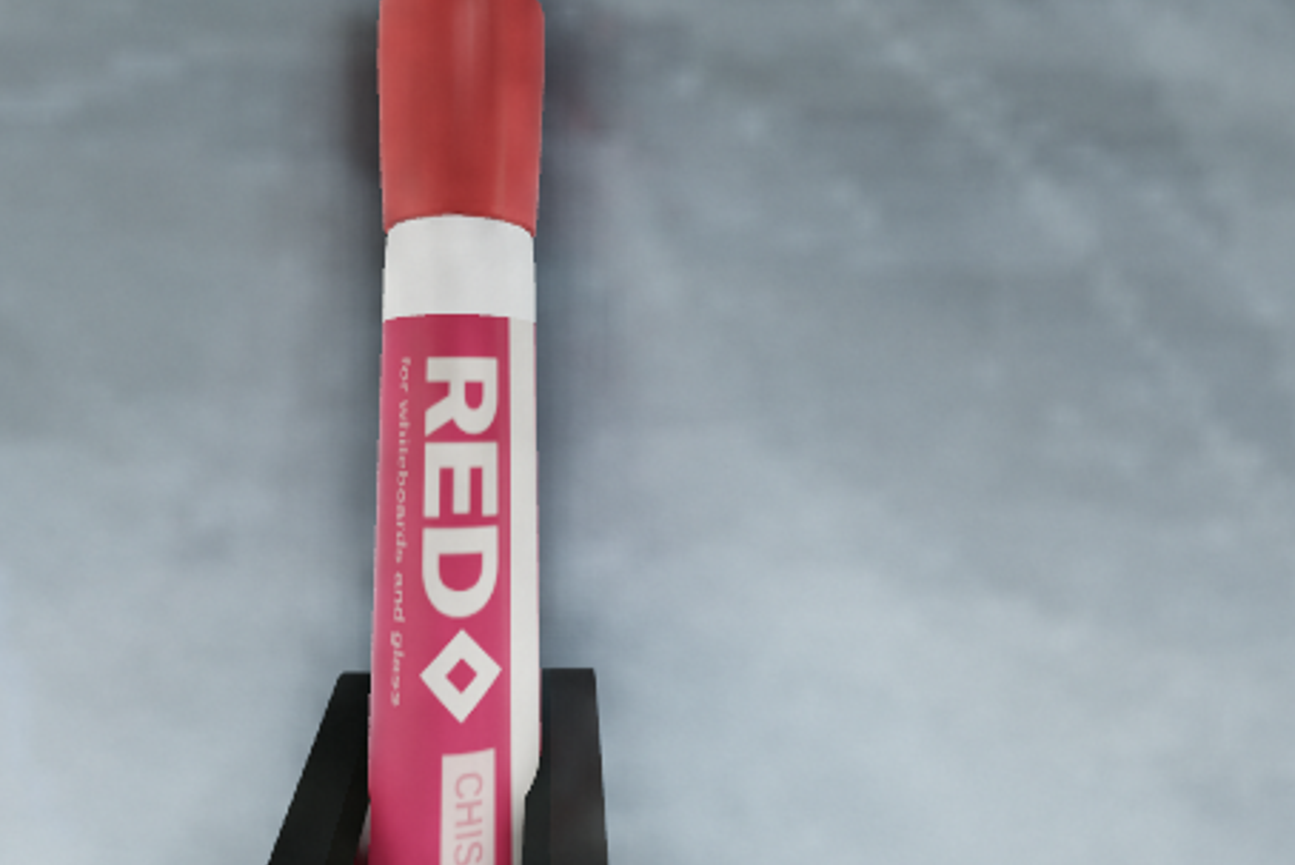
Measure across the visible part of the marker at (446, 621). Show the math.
True size ≈ 1.6 cm
Edges: (374, 621), (538, 623)
Size in the image = √((538 − 374)² + (623 − 621)²) = 164 px
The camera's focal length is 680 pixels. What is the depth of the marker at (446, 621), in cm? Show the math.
Depth = focal length × true size ÷ size in the image = 680 × 1.6 ÷ 164 = 6.6 cm
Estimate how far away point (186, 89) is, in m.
0.080
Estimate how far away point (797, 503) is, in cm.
8.8
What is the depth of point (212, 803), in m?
0.096
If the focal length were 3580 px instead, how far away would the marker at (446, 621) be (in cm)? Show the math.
Depth = focal length × true size ÷ size in the image = 3580 × 1.6 ÷ 164 = 34.9 cm
